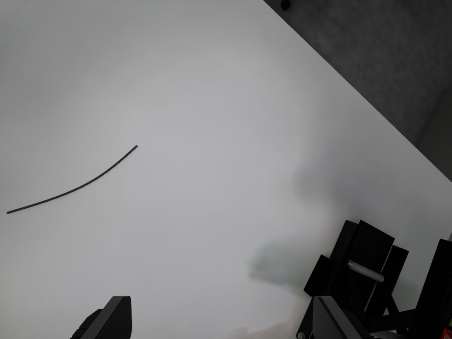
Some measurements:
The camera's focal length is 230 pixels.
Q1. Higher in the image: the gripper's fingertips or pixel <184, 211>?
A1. In the image, pixel <184, 211> appears higher than the gripper's fingertips.

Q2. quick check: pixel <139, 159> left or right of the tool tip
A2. The answer is left.

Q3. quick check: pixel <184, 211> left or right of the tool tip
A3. The answer is left.

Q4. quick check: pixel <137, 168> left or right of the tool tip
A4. The answer is left.

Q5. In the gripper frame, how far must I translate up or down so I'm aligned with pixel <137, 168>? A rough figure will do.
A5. 0.03 m up.

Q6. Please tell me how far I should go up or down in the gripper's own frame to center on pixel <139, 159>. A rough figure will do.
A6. Nudge it 0.05 m up.

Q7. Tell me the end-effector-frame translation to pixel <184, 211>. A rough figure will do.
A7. It's 0.10 m left, 0.07 m down and 0.42 m forward.

